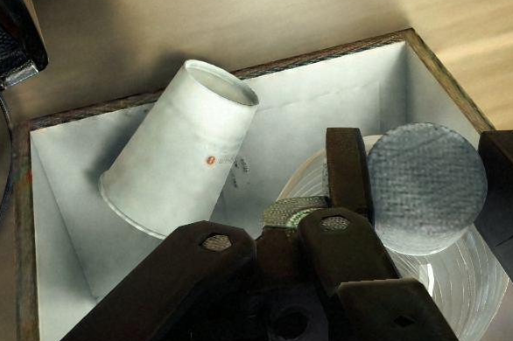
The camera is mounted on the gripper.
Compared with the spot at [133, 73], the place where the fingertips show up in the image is lower.
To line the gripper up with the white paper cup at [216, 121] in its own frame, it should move 6 cm left and 14 cm down.
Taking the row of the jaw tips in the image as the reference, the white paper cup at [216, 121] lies above it.
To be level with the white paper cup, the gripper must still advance 34 cm.
